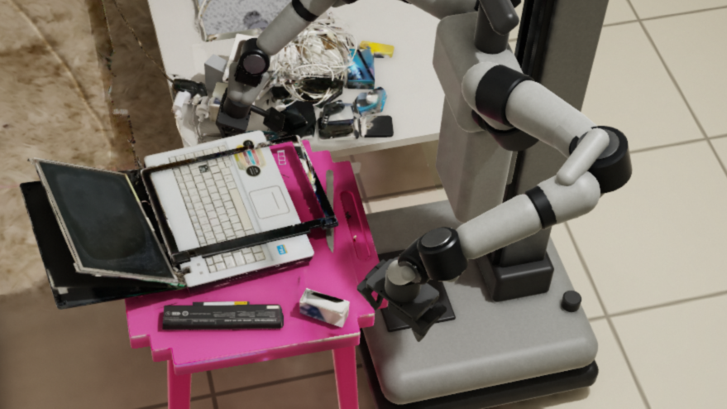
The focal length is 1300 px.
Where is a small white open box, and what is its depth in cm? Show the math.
Position in the image: (332, 308)
Endpoints: (300, 299), (348, 315)
Apparent size = sqrt((348 - 300)**2 + (315 - 299)**2) = 51 px
Actual size ~ 9.4 cm
Distance = focal length * actual size / apparent size = 1300 * 9.4 / 51 = 239.6 cm
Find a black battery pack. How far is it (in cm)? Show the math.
Position in the image: (203, 311)
Endpoints: (162, 315), (283, 315)
Apparent size = 283 - 162 = 121 px
Actual size ~ 22.0 cm
Distance = focal length * actual size / apparent size = 1300 * 22.0 / 121 = 236.4 cm
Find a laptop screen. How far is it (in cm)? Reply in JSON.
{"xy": [112, 251], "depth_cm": 236.1}
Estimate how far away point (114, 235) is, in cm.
240.6
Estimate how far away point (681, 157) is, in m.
3.330
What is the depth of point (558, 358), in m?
2.713
